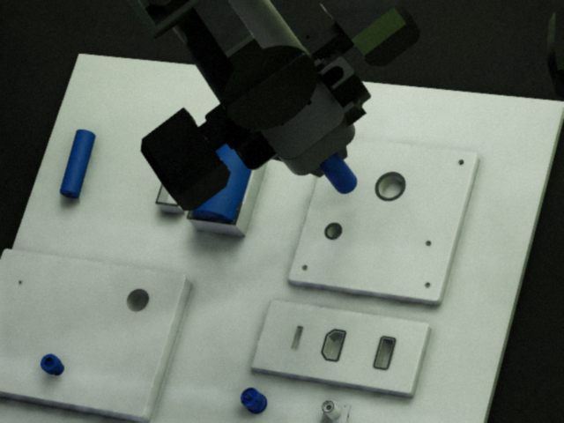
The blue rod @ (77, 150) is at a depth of 150 centimetres.
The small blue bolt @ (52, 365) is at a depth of 142 centimetres.
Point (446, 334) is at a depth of 136 centimetres.
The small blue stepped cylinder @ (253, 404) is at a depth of 137 centimetres.
